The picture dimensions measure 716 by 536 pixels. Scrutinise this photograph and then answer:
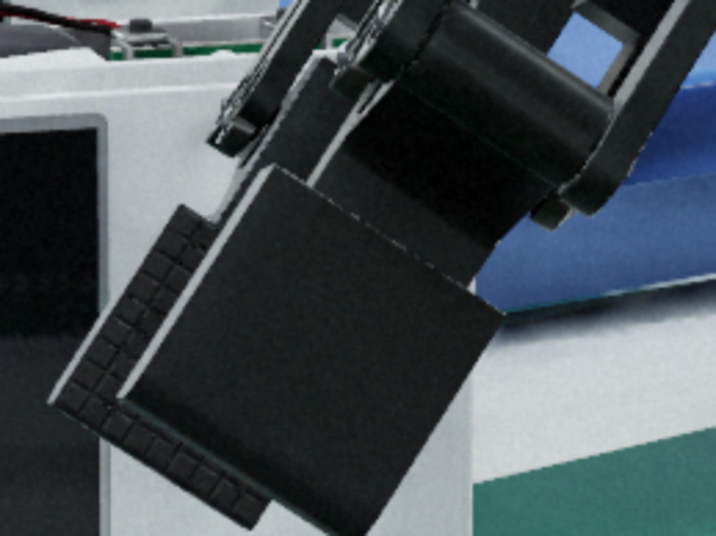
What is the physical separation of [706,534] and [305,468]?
18.9cm

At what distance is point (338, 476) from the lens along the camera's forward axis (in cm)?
31.8

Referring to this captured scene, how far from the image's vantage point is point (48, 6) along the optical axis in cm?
50.0

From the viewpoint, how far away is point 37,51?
1.440ft

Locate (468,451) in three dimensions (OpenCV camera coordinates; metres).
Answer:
(0.010, 0.017, 0.452)

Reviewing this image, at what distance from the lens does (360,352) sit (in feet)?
1.045

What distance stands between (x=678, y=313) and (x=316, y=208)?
0.896ft

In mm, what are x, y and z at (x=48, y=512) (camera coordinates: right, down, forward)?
(-28, 22, 440)

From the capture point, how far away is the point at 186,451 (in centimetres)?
37.2

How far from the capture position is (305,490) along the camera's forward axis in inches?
12.53

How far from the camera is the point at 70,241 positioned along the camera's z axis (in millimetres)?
435

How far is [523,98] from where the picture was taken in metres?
0.307

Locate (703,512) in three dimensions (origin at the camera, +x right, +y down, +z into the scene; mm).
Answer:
(36, 25, 509)

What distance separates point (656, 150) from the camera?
0.576 metres
